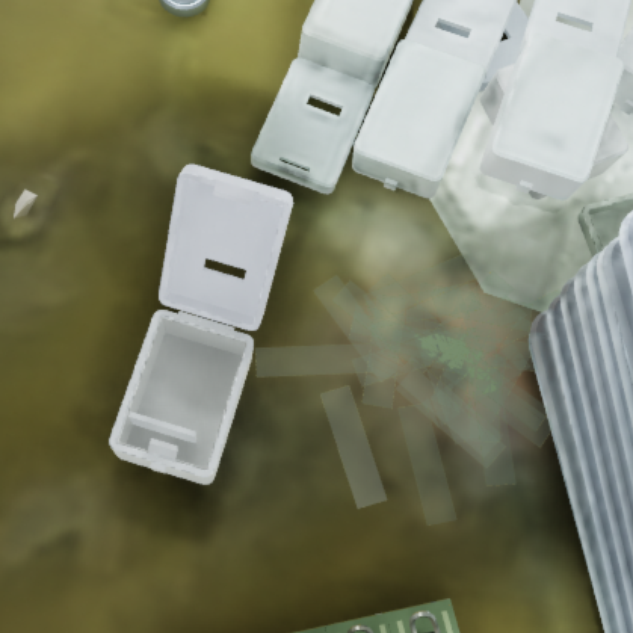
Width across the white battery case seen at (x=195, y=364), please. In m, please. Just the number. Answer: 0.018
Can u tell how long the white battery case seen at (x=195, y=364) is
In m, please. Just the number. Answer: 0.051
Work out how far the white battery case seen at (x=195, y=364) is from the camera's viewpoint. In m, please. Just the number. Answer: 0.151
